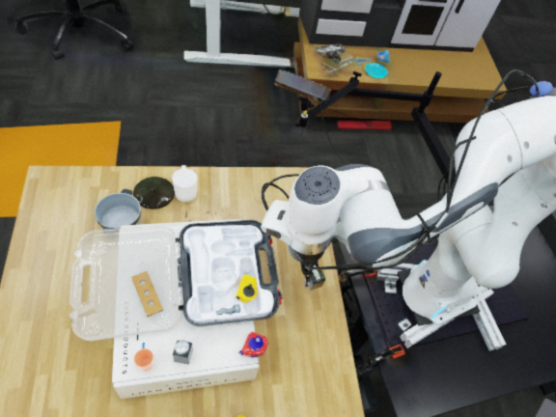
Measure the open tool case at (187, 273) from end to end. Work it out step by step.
Physical size ≈ 49.2 cm
Opposite edges: (70, 288), (276, 263)
Size in the image = √((276 - 70)² + (288 - 263)²) = 208 px
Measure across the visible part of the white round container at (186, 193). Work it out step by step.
Physical size ≈ 11.3 cm
Opposite edges: (184, 165), (184, 201)
Size in the image = 201 - 165 = 36 px
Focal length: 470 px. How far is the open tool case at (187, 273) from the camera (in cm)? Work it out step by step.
Depth = focal length · physical size / size in the image = 470 · 49.2 / 208 = 111.2 cm
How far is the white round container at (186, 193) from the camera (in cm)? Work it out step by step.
Depth = focal length · physical size / size in the image = 470 · 11.3 / 36 = 147.5 cm
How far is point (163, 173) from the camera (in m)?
1.531
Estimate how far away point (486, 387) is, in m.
1.316
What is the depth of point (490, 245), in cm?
102.6
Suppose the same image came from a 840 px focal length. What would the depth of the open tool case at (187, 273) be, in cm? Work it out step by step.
Depth = focal length · physical size / size in the image = 840 · 49.2 / 208 = 198.7 cm
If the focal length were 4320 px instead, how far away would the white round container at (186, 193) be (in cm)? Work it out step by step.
Depth = focal length · physical size / size in the image = 4320 · 11.3 / 36 = 1356.0 cm
